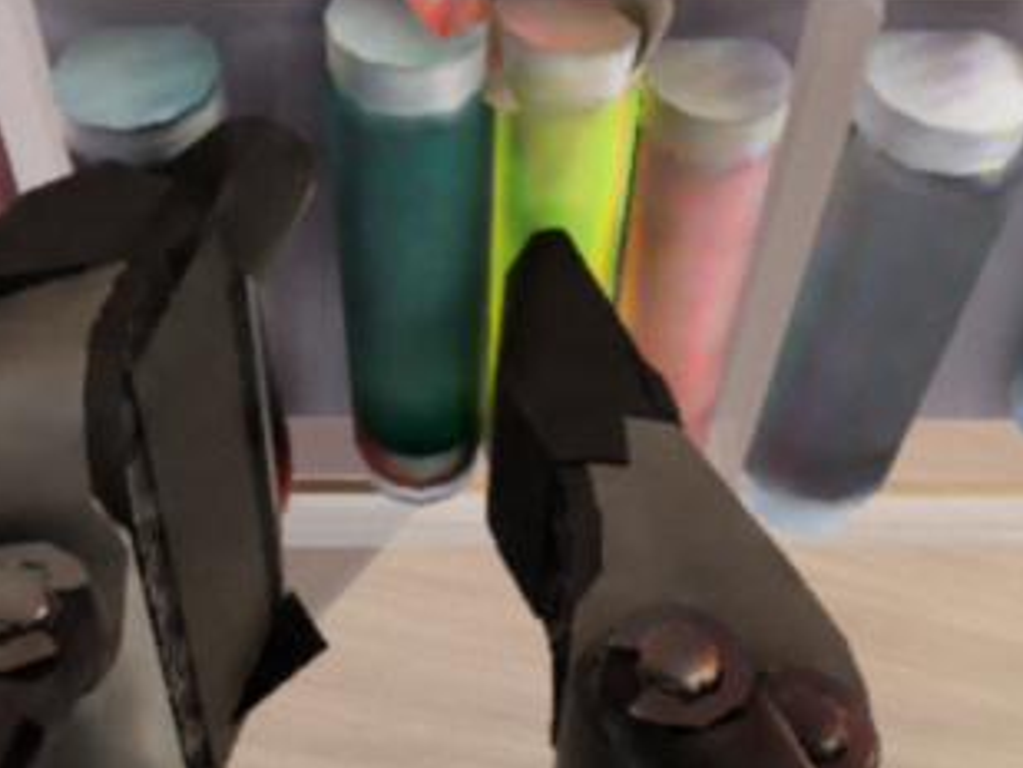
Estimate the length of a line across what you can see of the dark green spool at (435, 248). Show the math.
True size ≈ 1.5 cm
Edges: (337, 248), (489, 248)
Size in the image = 489 − 337 = 152 px
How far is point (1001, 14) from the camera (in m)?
0.122
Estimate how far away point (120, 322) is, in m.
0.089
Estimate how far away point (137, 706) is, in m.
0.088
